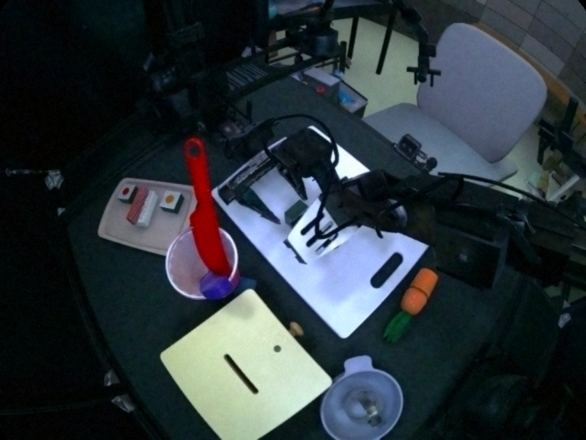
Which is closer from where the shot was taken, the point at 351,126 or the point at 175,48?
the point at 175,48

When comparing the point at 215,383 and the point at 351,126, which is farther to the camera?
the point at 351,126

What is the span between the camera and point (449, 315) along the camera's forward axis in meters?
0.362

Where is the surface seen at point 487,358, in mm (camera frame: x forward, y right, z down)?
(287, 337, 239)

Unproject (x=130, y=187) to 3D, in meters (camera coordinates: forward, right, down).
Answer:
(0.443, -0.344, -0.068)

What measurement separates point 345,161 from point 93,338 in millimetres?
608

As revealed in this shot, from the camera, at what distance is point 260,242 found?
0.417 meters

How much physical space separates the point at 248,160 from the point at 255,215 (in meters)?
0.106

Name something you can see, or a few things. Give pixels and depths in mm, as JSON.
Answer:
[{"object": "block", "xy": [169, 203], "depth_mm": 427}, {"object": "blue utensil", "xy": [222, 283], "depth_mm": 232}, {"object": "red utensil", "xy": [202, 229], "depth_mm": 311}, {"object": "wooden box", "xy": [248, 357], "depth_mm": 245}, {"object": "orange toy carrot", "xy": [402, 321], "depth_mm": 337}]

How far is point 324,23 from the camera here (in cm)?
62.7

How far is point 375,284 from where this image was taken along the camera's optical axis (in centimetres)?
39.1

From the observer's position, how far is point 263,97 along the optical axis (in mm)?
607

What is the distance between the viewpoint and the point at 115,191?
1.493ft

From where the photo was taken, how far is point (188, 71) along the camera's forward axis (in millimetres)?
301

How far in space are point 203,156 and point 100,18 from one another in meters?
0.594

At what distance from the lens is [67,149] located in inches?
18.87

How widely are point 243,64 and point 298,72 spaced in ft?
1.288
